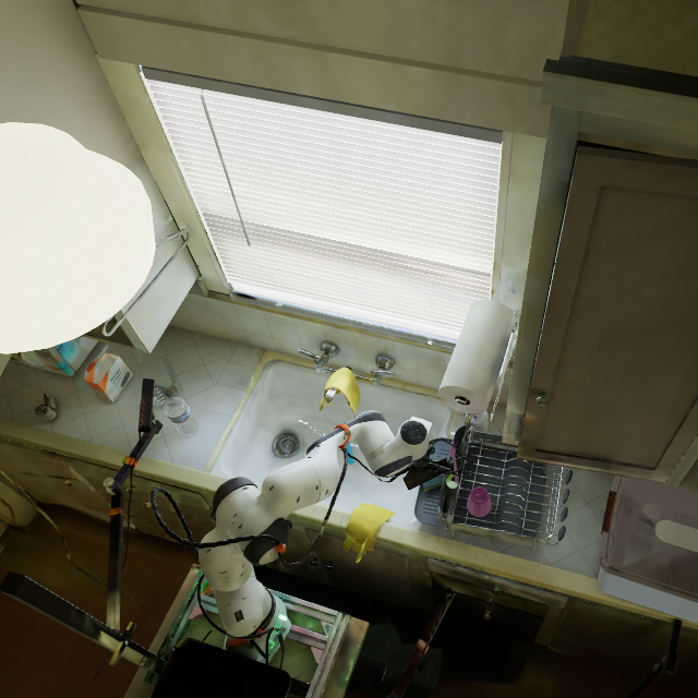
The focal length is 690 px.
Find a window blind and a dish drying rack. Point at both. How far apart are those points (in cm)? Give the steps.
Window blind: pixel (405, 213), depth ≈ 178.2 cm
Dish drying rack: pixel (489, 438), depth ≈ 226.3 cm
Difference in the image plane ≈ 68.8 cm
Depth difference = 226.3 - 178.2 = 48.1 cm
Total distance = √(difference in the image plane² + depth difference²) = √(68.8² + 48.1²) = 83.9 cm
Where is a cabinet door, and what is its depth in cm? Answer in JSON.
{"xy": [604, 396], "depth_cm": 160.4}
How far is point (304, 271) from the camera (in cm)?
211.3
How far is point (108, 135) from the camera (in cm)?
174.3
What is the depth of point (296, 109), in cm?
159.8
